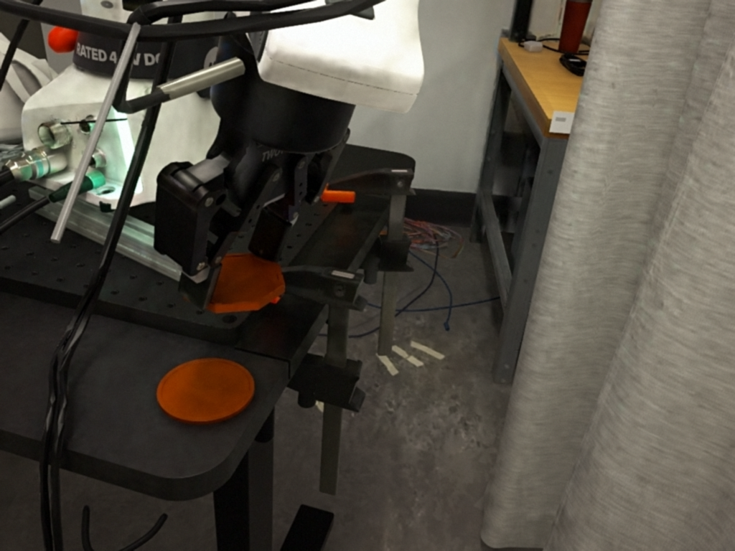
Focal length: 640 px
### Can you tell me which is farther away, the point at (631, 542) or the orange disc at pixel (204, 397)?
Comparing the point at (631, 542) with the orange disc at pixel (204, 397), the object at greater depth is the point at (631, 542).

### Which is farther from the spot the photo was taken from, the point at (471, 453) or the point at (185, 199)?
Comparing the point at (185, 199) and the point at (471, 453), the more distant object is the point at (471, 453).

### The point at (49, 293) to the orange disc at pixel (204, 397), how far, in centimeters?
distance from the point at (49, 293) to the orange disc at pixel (204, 397) is roughly 18.1 centimetres

